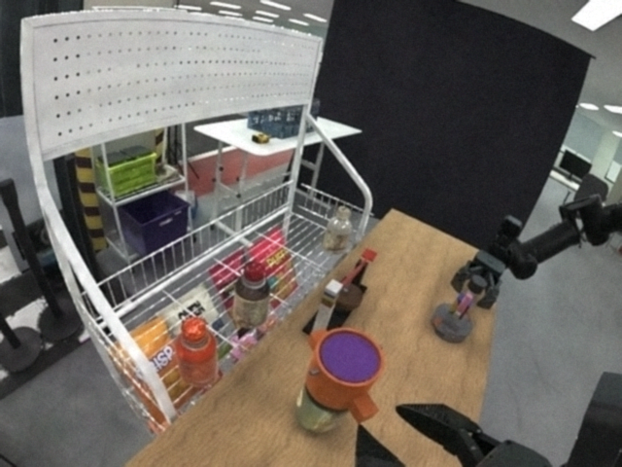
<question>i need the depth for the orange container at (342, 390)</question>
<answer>27.6 centimetres</answer>
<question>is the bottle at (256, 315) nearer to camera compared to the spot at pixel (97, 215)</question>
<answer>yes</answer>
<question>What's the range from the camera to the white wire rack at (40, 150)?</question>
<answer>28.1 centimetres</answer>
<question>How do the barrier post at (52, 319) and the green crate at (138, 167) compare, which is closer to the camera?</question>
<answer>the barrier post</answer>
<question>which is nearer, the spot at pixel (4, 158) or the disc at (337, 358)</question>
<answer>the disc at (337, 358)</answer>
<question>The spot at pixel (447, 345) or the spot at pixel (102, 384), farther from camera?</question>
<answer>the spot at pixel (102, 384)</answer>
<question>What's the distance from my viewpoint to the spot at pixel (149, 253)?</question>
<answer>163.4 centimetres</answer>
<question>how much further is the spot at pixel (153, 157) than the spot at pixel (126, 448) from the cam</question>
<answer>75.3 centimetres</answer>
